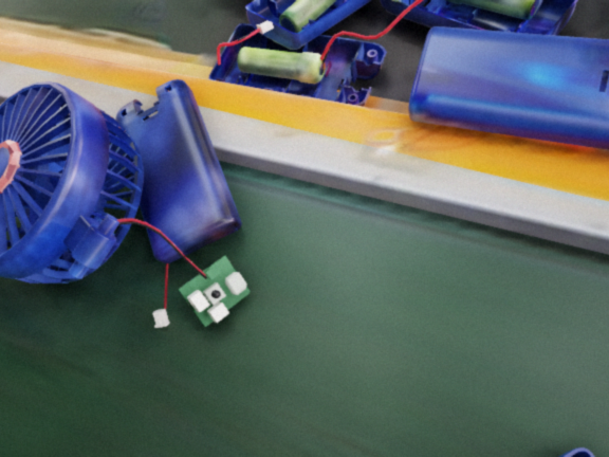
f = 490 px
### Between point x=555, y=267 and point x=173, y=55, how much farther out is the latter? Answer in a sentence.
It's 4.2 in farther away.

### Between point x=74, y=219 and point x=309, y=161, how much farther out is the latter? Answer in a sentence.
It's 1.4 in farther away.

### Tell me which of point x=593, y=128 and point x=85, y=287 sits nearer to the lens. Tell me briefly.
Point x=593, y=128, I think.

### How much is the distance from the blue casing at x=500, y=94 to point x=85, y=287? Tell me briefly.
Roughly 8.0 in in a straight line.

